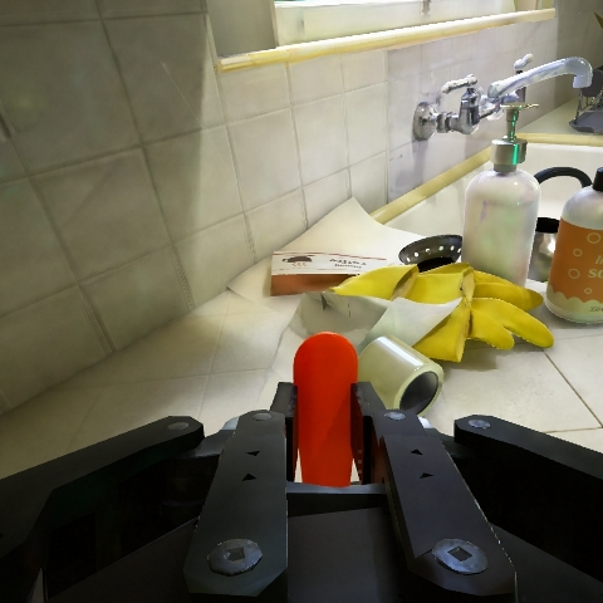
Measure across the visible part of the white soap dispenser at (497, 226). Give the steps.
Physical size ≈ 11.3 cm
Edges: (489, 273), (508, 164)
Size in the image = √((508 − 489)² + (273 − 164)²) = 111 px
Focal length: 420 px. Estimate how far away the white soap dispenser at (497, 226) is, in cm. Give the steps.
Distance from the camera = focal length × physical size ÷ size in the image = 420 × 11.3 ÷ 111 = 42.8 cm
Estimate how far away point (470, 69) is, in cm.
88.1
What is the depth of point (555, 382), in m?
0.370
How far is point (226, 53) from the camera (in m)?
0.477
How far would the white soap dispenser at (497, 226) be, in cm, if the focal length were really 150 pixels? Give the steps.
Distance from the camera = focal length × physical size ÷ size in the image = 150 × 11.3 ÷ 111 = 15.3 cm
